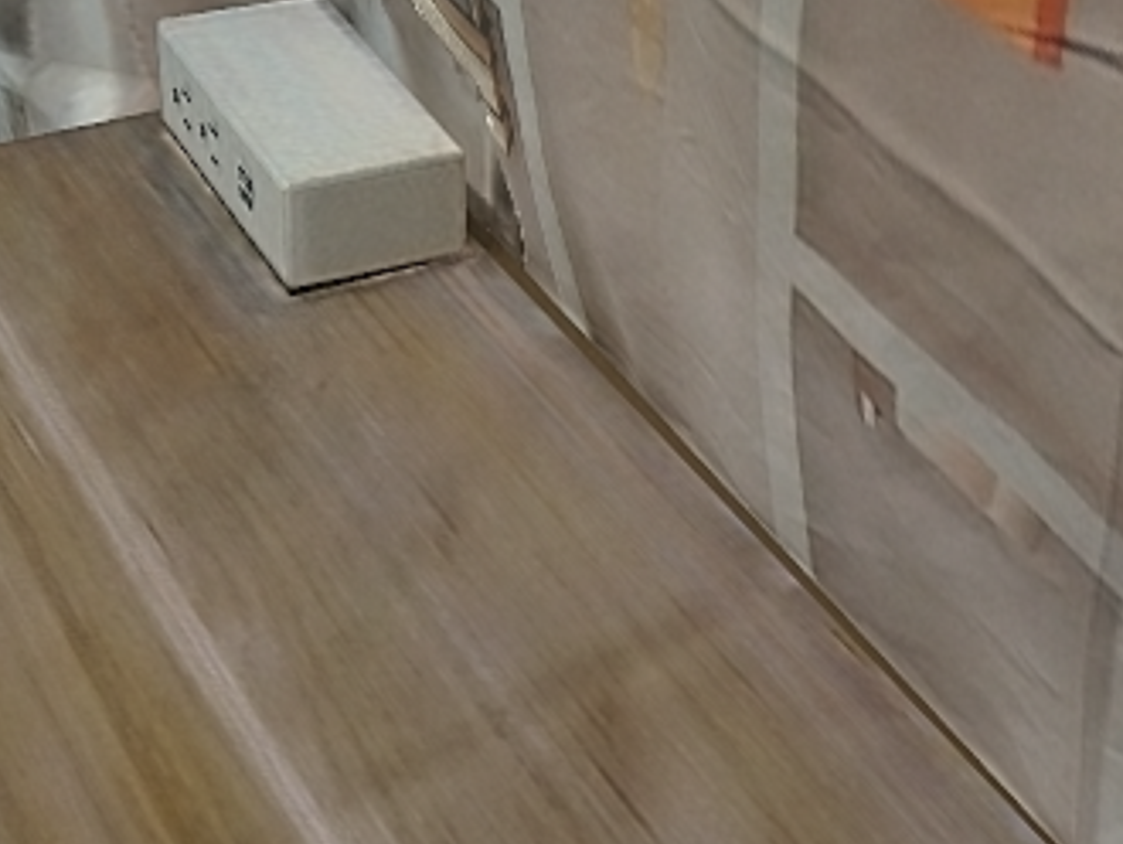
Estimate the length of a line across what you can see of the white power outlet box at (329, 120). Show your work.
Physical span ≈ 8.1 cm
Endpoints: (221, 202), (394, 72)
Apparent span = √((394 − 221)² + (202 − 72)²) = 216 px
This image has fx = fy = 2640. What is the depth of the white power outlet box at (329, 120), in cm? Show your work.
Distance from the camera = focal length × physical span / apparent span = 2640 × 8.1 / 216 = 99.0 cm
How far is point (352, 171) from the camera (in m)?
0.932
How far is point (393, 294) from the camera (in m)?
0.954
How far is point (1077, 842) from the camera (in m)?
0.726
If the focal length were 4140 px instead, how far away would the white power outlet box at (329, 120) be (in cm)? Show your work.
Distance from the camera = focal length × physical span / apparent span = 4140 × 8.1 / 216 = 155.2 cm
